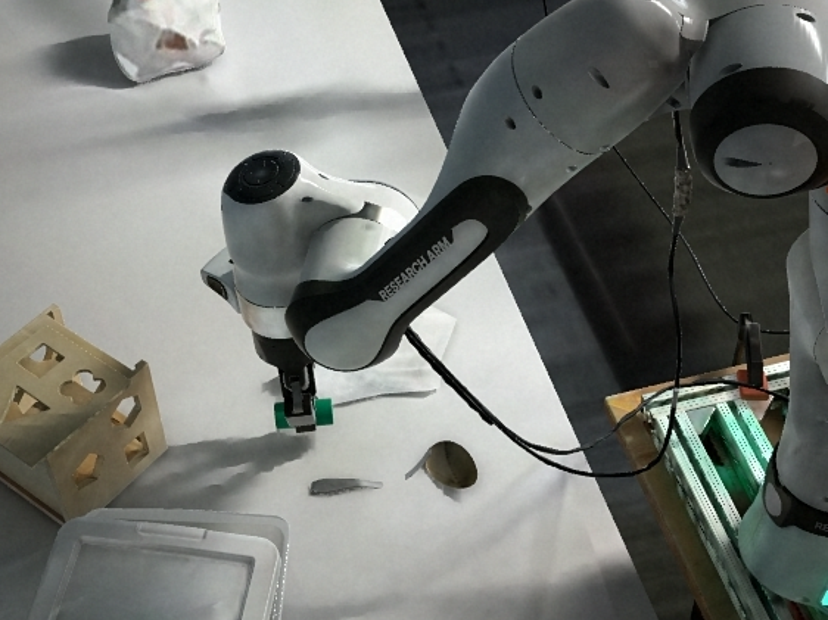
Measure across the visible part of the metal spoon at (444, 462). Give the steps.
Real size: about 6.2 cm
Opposite edges: (421, 459), (477, 468)
Size in pixels = sqrt((477 - 421)^2 + (468 - 459)^2) = 57 px
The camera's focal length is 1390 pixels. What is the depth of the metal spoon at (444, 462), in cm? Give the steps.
Depth = focal length * real size / size in pixels = 1390 * 6.2 / 57 = 151.2 cm
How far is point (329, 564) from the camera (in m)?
1.392
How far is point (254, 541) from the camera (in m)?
1.277
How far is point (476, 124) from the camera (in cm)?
106.8
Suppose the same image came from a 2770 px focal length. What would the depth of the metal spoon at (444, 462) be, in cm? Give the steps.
Depth = focal length * real size / size in pixels = 2770 * 6.2 / 57 = 301.3 cm
